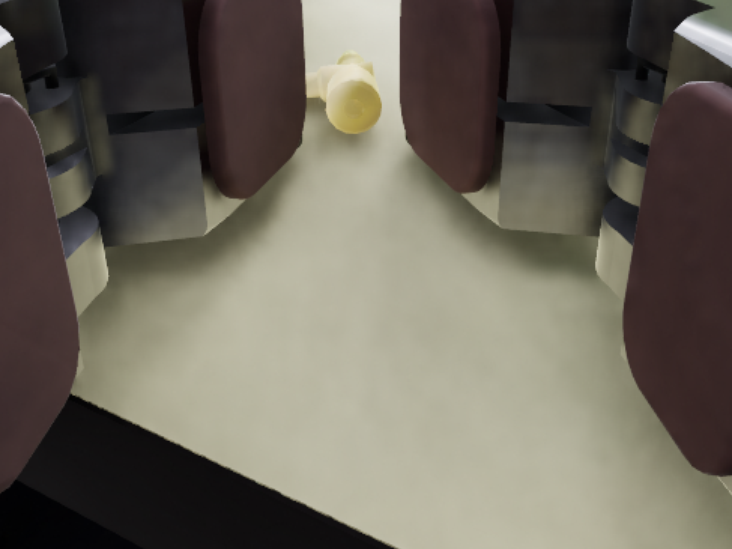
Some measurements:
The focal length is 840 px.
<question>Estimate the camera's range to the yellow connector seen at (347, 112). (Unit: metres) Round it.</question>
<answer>The depth is 0.15 m.</answer>
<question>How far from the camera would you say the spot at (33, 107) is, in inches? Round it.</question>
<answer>About 4 in from the camera.</answer>
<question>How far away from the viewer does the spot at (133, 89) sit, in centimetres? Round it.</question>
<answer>About 10 cm.</answer>
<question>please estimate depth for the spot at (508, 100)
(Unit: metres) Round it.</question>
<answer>It's 0.10 m away.</answer>
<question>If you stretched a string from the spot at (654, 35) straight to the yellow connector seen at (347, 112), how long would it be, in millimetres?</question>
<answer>71 mm or so.</answer>
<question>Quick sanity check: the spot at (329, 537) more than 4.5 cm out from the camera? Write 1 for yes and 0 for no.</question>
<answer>1</answer>
